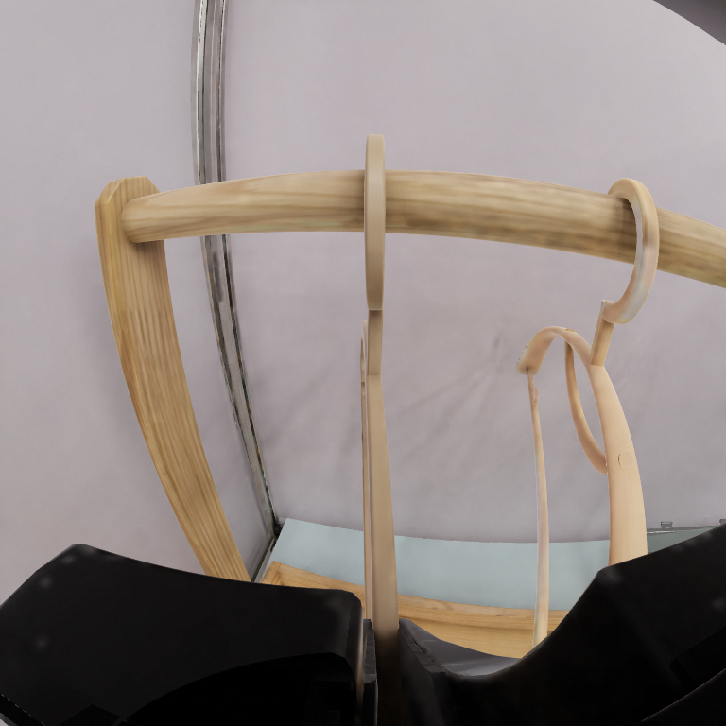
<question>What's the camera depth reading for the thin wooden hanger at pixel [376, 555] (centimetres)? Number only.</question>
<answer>10.2</answer>
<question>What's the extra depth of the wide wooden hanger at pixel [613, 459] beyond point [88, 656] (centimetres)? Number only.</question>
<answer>9.3</answer>
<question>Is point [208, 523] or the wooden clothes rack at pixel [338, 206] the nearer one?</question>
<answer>wooden clothes rack at pixel [338, 206]</answer>
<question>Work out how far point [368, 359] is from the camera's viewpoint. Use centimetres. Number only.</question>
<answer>17.6</answer>
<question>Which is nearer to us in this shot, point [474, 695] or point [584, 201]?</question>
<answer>point [474, 695]</answer>
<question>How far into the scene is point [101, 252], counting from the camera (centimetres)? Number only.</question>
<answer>17.2</answer>
